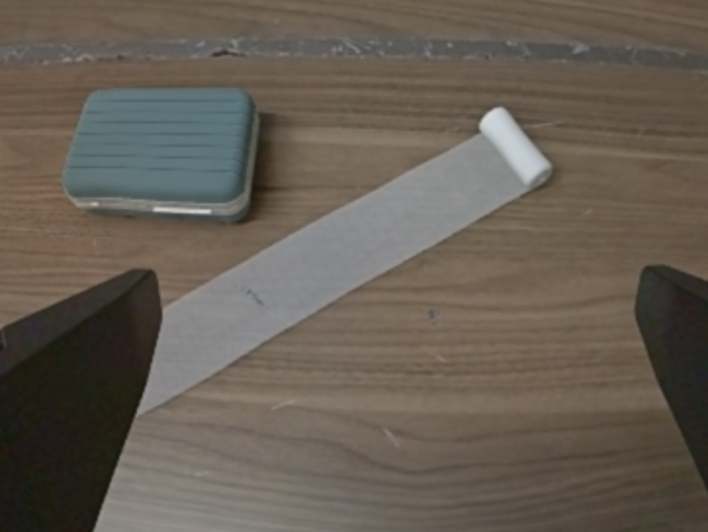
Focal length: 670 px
range to the white bandage at pixel column 221, row 331 = 38.6 centimeters
range to the small teal case at pixel column 188, row 175 = 38.1 centimeters
range to point column 656, row 94 = 45.1 centimeters
